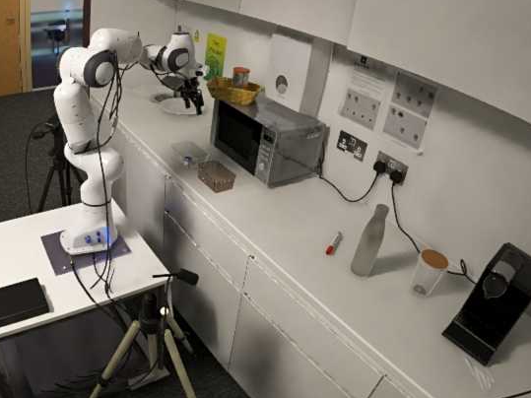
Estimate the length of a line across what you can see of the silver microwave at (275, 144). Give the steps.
Actual size ≈ 52.4 cm
Edge pixels: (212, 112), (317, 165)
Apparent size = √((317 − 212)² + (165 − 112)²) = 118 px
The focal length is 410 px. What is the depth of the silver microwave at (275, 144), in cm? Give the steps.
Depth = focal length × actual size ÷ apparent size = 410 × 52.4 ÷ 118 = 182.1 cm
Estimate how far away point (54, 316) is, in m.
1.132
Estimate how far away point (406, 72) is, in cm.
135.0
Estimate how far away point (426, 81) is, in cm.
129.5
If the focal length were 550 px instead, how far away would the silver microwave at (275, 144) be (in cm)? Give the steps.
Depth = focal length × actual size ÷ apparent size = 550 × 52.4 ÷ 118 = 244.2 cm
